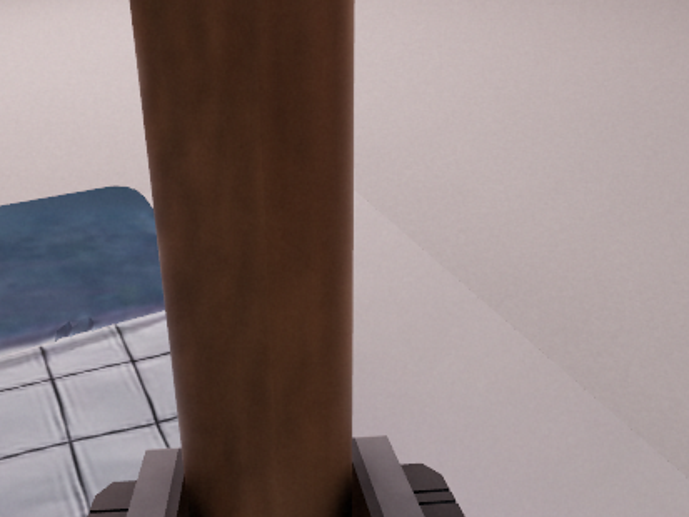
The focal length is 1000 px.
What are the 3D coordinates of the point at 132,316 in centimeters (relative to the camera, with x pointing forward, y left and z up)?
(50.8, 10.9, -3.0)

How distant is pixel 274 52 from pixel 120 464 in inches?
13.11

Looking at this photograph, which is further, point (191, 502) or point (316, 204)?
point (191, 502)

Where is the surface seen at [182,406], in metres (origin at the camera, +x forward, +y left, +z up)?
(0.130, 0.021, -0.019)

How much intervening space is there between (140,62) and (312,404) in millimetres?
47

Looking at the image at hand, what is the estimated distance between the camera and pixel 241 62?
0.101 m

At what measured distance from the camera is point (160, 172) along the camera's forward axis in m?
0.112

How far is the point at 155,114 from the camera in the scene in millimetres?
108

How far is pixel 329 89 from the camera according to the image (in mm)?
107

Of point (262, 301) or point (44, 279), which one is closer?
point (262, 301)

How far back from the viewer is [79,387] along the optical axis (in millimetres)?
447

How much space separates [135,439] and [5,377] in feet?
0.266

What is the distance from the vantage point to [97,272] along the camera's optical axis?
0.543m

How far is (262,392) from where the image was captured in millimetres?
122

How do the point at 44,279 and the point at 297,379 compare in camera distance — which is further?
the point at 44,279

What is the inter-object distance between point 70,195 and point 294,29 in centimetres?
55.2

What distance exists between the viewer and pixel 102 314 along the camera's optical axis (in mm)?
507
